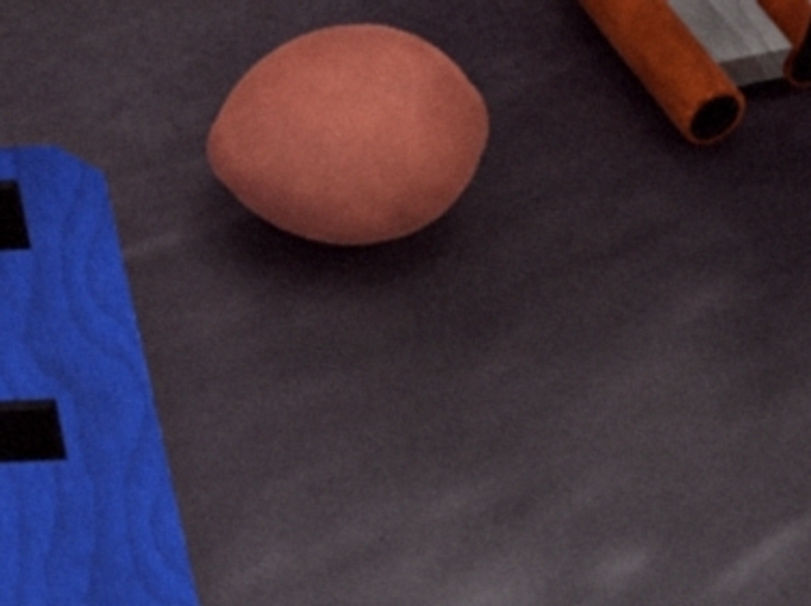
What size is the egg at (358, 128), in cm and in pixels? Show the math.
Real span ≈ 4.6 cm
Endpoints: (266, 221), (438, 49)
Apparent span = √((438 - 266)² + (221 - 49)²) = 243 px
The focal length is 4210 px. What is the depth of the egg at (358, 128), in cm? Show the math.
Depth = focal length × real span / apparent span = 4210 × 4.6 / 243 = 79.7 cm
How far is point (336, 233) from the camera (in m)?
0.800
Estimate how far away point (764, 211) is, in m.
0.838
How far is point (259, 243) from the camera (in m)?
0.816
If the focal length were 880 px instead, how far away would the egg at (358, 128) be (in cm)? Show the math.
Depth = focal length × real span / apparent span = 880 × 4.6 / 243 = 16.7 cm
